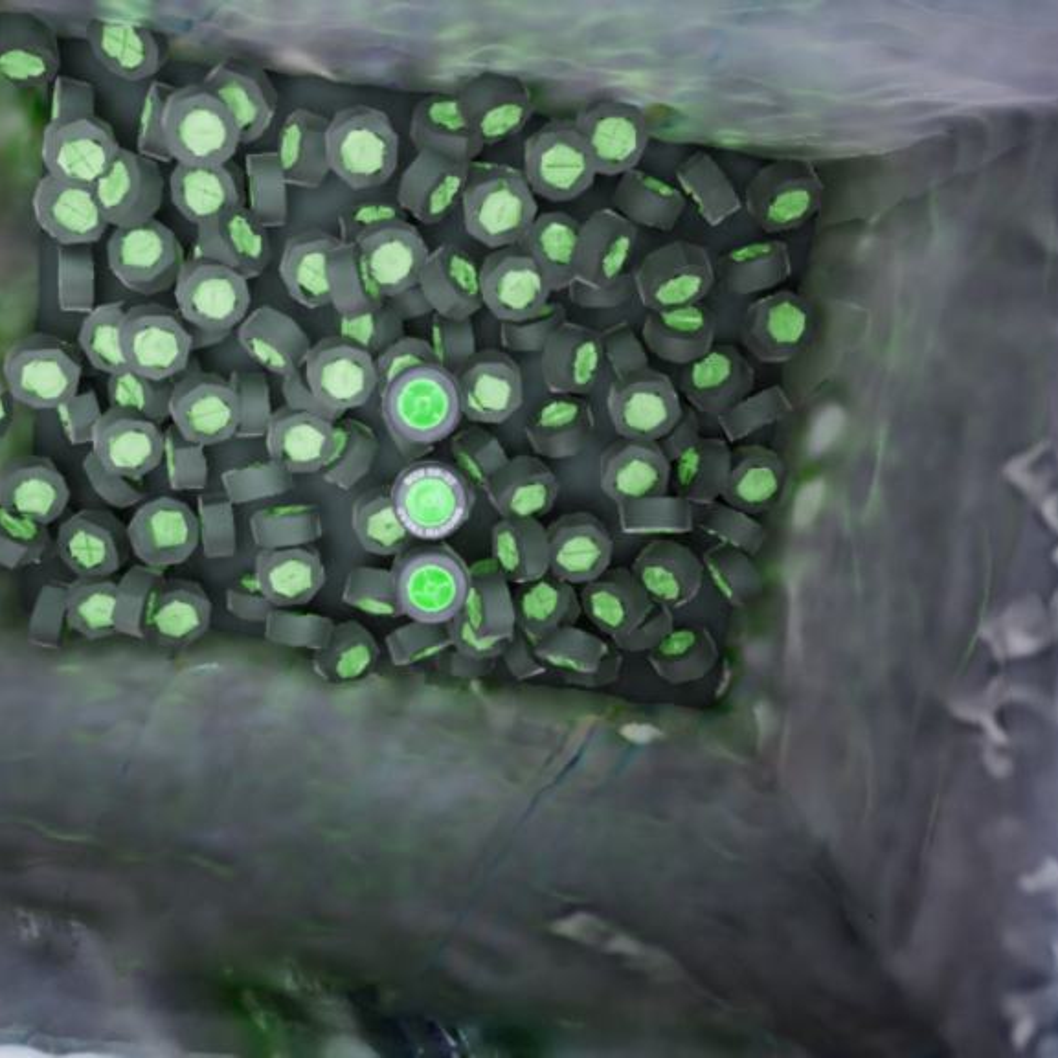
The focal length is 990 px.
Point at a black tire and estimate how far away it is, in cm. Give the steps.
Pixel: (414, 528)
Edges: (429, 461), (429, 539)
Span in pixels = 539 - 461 = 78 px
True span: about 5.1 cm
Depth = focal length * true span / span in pixels = 990 * 5.1 / 78 = 64.7 cm
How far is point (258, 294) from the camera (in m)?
0.718
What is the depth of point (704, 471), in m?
0.707
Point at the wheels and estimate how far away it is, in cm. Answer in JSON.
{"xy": [155, 349], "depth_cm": 65.9}
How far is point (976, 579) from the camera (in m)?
0.475
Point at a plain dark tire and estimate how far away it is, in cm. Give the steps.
Pixel: (454, 408)
Edges: (383, 403), (462, 403)
Span in pixels = 462 - 383 = 79 px
True span: about 5.0 cm
Depth = focal length * true span / span in pixels = 990 * 5.0 / 79 = 62.7 cm
